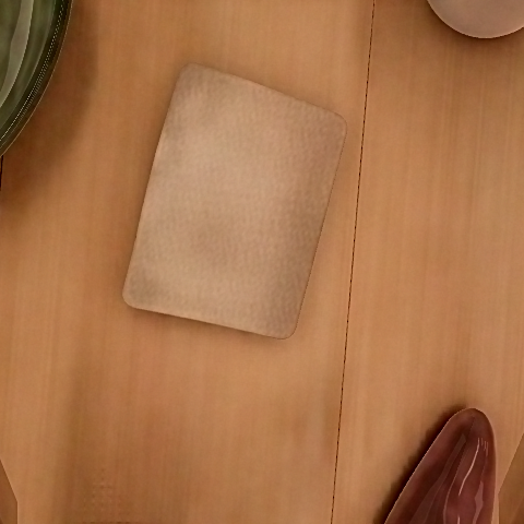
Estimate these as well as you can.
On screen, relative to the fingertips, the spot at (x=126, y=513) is lower.
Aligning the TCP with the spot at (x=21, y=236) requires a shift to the left.
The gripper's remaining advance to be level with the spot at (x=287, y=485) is 2.6 inches.
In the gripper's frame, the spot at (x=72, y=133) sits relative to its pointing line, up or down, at 1.5 inches up.
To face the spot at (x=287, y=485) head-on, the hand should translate 0.6 inches right and 4.1 inches down.
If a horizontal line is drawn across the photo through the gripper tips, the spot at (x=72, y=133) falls above it.
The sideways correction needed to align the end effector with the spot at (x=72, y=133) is 3.2 inches left.
